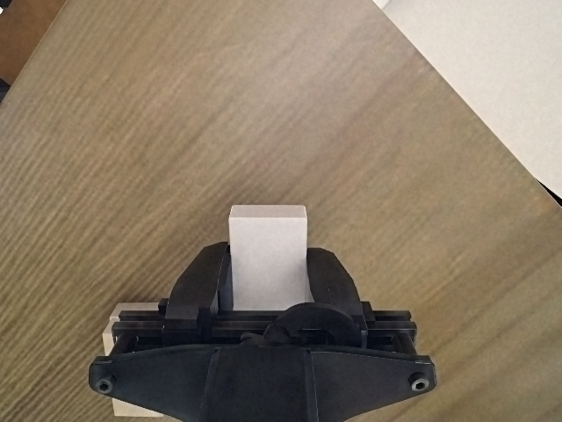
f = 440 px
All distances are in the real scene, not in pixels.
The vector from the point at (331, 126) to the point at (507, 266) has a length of 13 cm.
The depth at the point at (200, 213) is 25 cm.
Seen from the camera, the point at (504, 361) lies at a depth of 28 cm.
